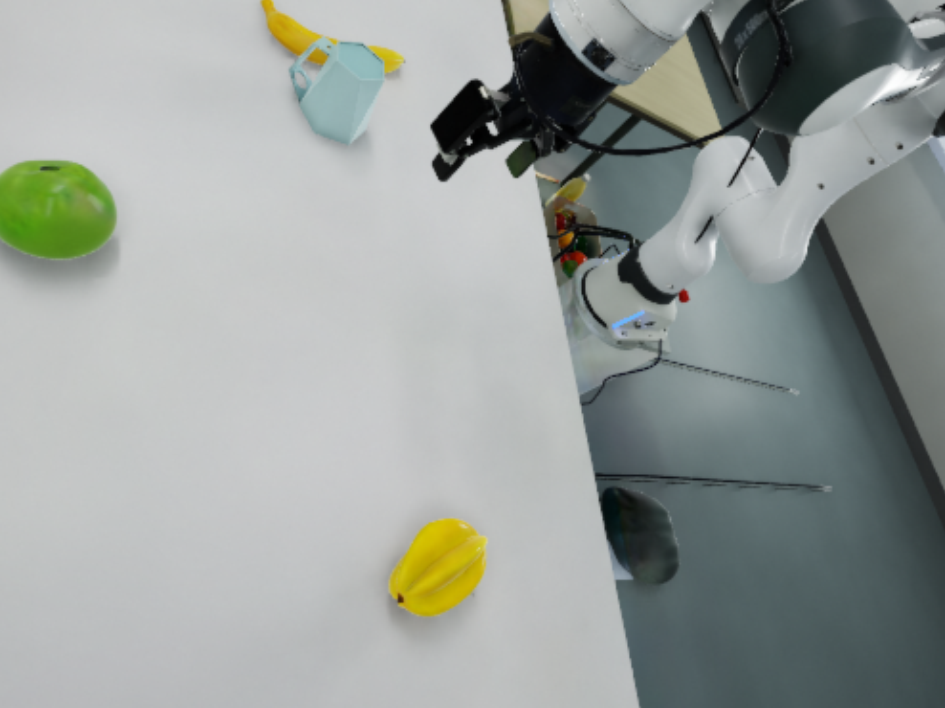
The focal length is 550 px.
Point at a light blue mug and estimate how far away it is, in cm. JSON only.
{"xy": [329, 106], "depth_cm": 67.7}
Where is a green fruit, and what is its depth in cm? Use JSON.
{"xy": [48, 205], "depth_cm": 43.3}
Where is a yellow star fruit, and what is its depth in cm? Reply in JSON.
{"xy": [423, 573], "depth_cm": 50.5}
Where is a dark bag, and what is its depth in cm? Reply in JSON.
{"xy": [634, 548], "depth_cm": 163.0}
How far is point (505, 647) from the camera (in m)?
0.572
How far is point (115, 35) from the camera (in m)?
0.604
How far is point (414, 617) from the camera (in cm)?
53.2
